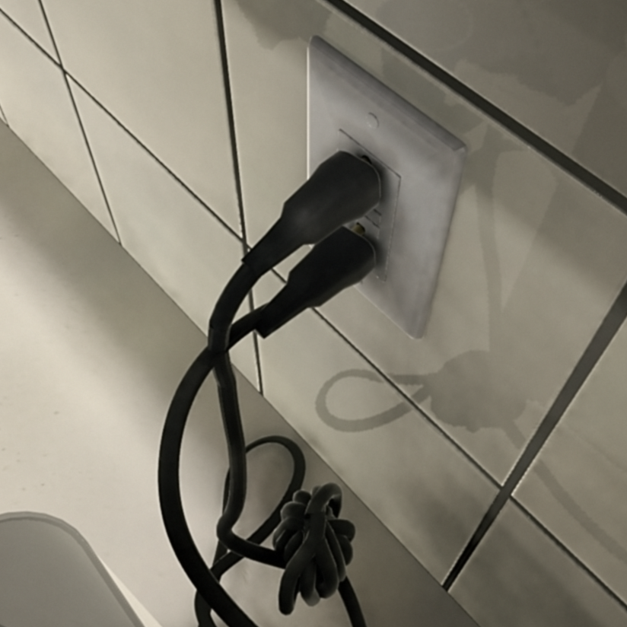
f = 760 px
Question: Could you check which is nearer to the camera, the bundled power cord at (309, 523) or the black power plug at (301, 221)?
Answer: black power plug

Question: is the camera less than 30 inches away from pixel (294, 596)
Reply YES or NO.
Answer: YES

Question: Which is the more distant of pixel (324, 440) and pixel (64, 176)?
Answer: pixel (64, 176)

Question: Check whether the distance from the camera to pixel (233, 0) is below 6 inches. Reply YES or NO.
Answer: NO

Question: Can you measure pixel (103, 419) to the bundled power cord at (309, 523) (inches)? Digits only.
Answer: 10.6

Question: If I'm looking through this camera, how far away is pixel (91, 75) (inches)? Digits only.
Answer: 19.3

Question: Compare the depth of pixel (103, 419) and pixel (567, 470). Which is farther?
Answer: pixel (103, 419)

